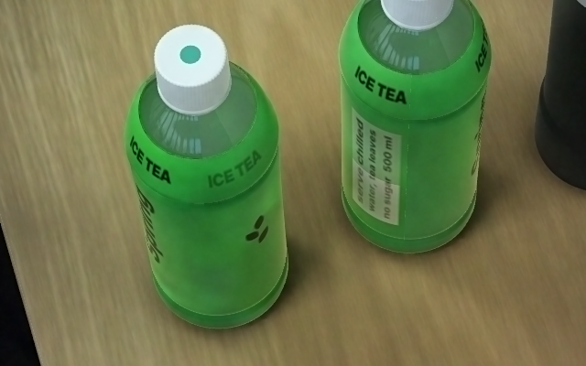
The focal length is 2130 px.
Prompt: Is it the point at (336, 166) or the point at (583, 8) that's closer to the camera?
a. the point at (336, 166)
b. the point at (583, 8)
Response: b

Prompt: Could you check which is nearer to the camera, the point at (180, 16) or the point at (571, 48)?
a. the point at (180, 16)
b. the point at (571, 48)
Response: b

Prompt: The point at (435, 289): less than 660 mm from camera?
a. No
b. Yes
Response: a

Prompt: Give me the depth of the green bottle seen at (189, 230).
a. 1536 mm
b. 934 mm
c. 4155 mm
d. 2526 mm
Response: b

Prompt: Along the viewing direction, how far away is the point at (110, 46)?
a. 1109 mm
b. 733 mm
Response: a

